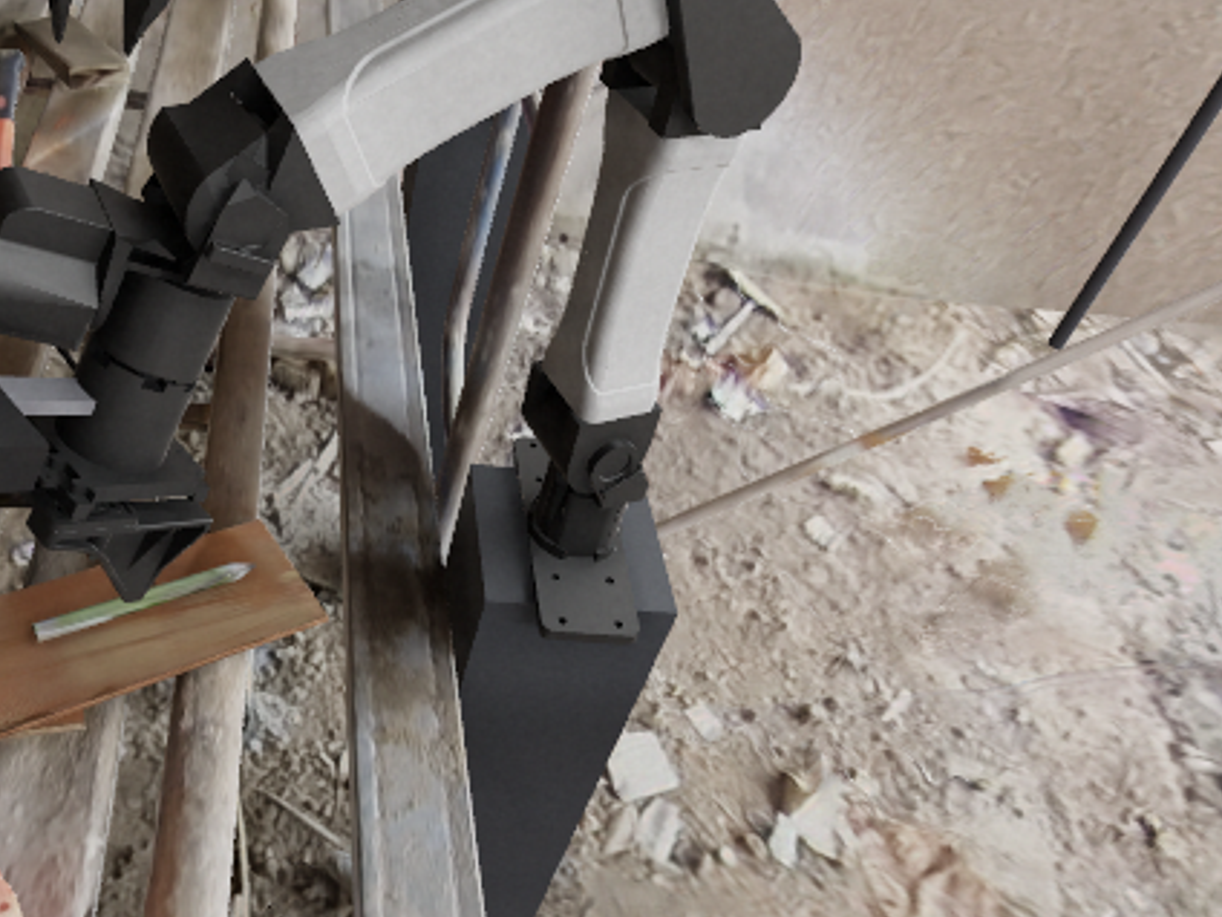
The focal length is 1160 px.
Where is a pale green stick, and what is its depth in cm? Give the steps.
Location: (79, 621)
Opposite edges: (34, 633), (256, 564)
Span in the image = √((256 − 34)² + (633 − 564)²) = 232 px
Actual span ≈ 14.2 cm
Distance from the camera = focal length × actual span ÷ span in the image = 1160 × 14.2 ÷ 232 = 71.0 cm
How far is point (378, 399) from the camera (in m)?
1.034
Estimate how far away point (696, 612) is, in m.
2.150
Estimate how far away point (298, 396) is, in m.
2.339
